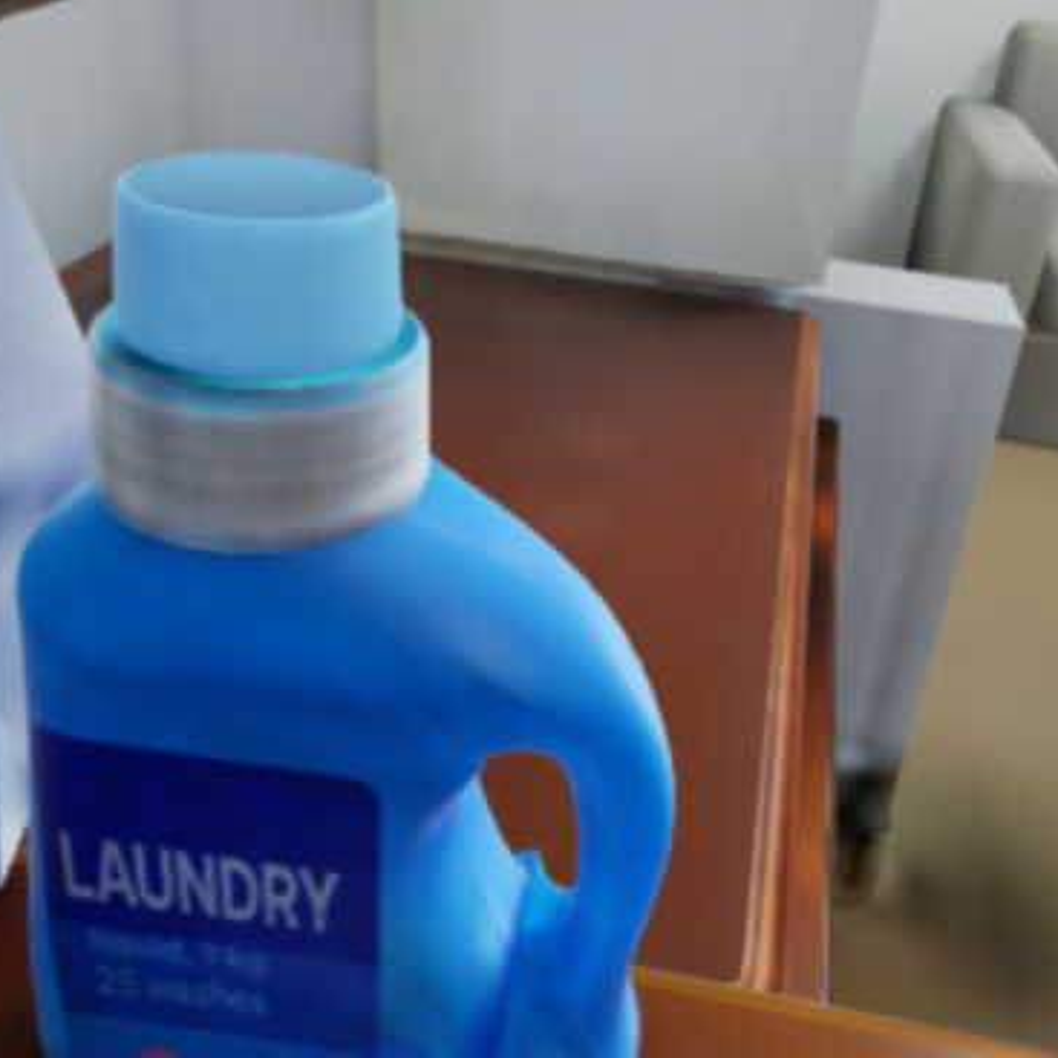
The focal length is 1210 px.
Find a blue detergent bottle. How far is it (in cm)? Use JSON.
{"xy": [307, 722], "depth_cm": 23.0}
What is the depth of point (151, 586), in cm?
21.9
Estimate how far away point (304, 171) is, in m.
0.224
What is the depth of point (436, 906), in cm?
26.3
